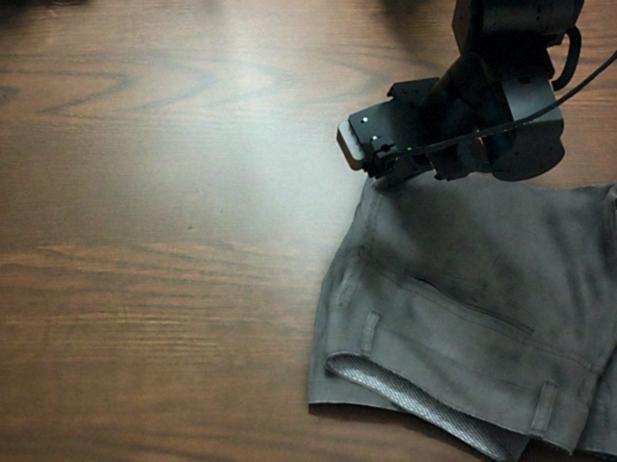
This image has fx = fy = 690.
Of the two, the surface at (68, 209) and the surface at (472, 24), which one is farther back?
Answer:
surface at (68, 209)
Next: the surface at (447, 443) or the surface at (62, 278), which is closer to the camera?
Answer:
surface at (447, 443)
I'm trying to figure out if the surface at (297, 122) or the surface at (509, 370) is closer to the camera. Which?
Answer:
surface at (509, 370)
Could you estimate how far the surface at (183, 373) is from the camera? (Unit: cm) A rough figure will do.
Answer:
65
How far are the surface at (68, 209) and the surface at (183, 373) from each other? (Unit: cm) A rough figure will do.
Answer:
24
